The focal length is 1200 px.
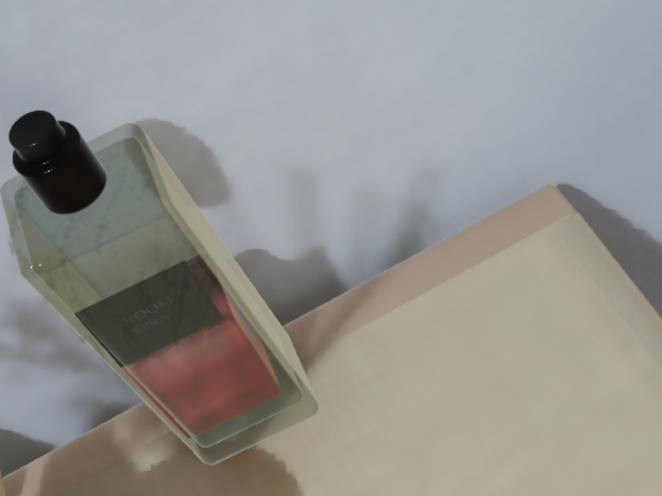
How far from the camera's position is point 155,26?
354mm

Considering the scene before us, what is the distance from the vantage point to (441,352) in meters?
0.417

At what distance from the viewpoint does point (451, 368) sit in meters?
0.412

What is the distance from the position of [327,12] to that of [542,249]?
0.393 feet

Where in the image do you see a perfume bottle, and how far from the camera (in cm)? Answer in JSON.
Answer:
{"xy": [150, 313], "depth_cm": 34.7}

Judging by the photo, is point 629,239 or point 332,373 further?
point 629,239

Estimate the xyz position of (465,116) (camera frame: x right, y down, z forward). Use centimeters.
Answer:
(4.8, -4.7, 43.1)

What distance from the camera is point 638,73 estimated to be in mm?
452

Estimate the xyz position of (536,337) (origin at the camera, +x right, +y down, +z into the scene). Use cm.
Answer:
(7.0, 3.1, 40.9)

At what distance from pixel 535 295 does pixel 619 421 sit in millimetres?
58

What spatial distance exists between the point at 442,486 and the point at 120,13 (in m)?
0.178

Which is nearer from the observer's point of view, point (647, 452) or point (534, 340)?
point (647, 452)

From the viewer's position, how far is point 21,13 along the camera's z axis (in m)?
0.334

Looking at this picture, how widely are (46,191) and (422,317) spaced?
15.7cm

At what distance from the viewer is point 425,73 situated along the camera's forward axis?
0.409m

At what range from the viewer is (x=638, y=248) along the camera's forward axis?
53.6cm

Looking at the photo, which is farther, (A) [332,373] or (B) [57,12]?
(A) [332,373]

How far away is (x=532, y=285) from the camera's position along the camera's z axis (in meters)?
0.422
